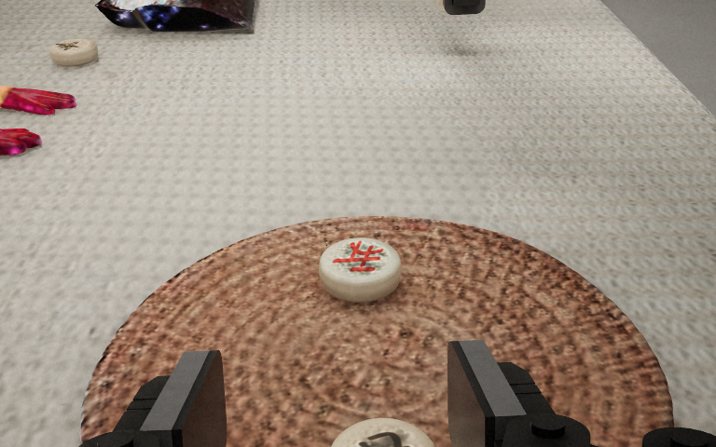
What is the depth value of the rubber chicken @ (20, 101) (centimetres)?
38.0 cm
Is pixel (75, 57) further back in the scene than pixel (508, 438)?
yes
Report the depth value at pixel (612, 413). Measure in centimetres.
19.7 cm
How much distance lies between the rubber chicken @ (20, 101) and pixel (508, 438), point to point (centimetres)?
34.2 cm
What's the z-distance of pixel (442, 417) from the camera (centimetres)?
19.6 cm
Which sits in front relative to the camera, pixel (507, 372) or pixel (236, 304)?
pixel (507, 372)
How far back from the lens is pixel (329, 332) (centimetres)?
22.6 cm
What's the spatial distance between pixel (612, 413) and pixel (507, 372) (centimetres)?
6.6 cm
